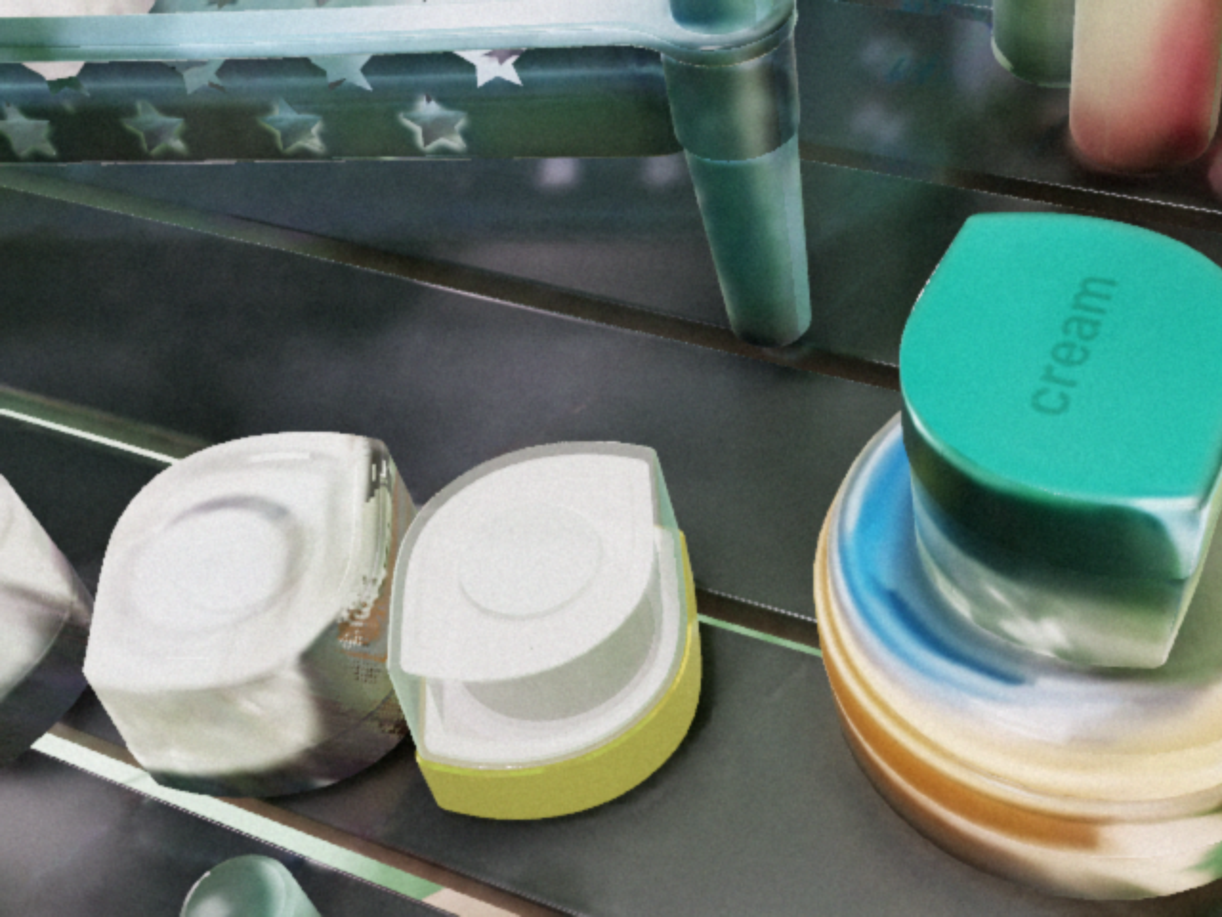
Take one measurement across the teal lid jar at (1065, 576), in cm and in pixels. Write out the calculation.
Actual span ≈ 4.0 cm
Opposite edges: (918, 547), (1189, 601)
Span in the image = √((1189 - 918)² + (601 - 547)²) = 276 px
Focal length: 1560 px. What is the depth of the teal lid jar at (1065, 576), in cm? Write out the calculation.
Depth = focal length · actual span / span in the image = 1560 · 4.0 / 276 = 22.6 cm
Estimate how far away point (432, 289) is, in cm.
34.9
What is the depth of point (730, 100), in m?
0.265
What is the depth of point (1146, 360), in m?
0.202
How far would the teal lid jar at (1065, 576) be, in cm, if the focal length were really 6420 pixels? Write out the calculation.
Depth = focal length · actual span / span in the image = 6420 · 4.0 / 276 = 93.0 cm
